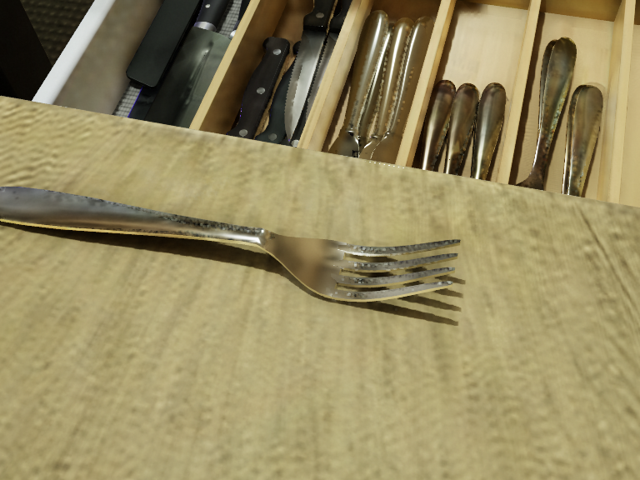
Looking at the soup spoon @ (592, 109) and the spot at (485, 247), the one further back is the soup spoon @ (592, 109).
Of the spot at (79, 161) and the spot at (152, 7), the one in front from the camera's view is the spot at (79, 161).
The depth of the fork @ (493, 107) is 474 mm.
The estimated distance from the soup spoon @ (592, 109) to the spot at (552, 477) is 305 mm.
